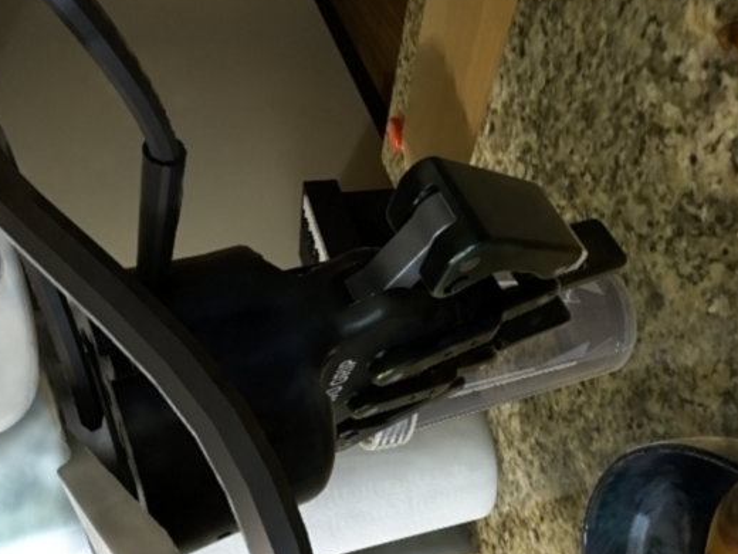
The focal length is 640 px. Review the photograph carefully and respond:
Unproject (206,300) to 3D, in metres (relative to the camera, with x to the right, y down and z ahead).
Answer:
(-0.037, 0.006, 0.151)

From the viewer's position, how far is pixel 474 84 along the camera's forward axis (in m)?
0.69

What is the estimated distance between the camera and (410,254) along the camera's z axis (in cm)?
15.6

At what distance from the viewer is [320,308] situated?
6.21 inches

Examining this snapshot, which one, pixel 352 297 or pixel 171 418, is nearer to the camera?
pixel 171 418

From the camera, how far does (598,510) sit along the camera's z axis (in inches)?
12.06

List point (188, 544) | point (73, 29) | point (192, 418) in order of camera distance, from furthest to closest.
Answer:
point (188, 544), point (73, 29), point (192, 418)

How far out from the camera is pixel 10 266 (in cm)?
12.0

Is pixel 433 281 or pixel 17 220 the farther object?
pixel 433 281

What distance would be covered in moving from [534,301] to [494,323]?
0.061 feet

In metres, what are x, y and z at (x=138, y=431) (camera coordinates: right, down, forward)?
(-0.047, 0.032, 0.133)

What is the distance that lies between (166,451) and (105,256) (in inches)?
3.55

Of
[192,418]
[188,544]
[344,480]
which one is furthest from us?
[344,480]

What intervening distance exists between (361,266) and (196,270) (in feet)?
0.13

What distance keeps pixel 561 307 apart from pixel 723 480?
11.8cm

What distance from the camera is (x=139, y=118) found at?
0.11 metres

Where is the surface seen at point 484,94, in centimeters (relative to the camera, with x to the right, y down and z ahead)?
(12.1, -18.8, 67.6)

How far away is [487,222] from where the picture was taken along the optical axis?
149 millimetres

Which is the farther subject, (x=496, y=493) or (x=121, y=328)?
(x=496, y=493)

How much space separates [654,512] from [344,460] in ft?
0.86

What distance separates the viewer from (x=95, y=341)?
0.463ft

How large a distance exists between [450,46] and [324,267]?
25.19 inches

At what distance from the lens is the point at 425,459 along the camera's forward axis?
0.53 metres
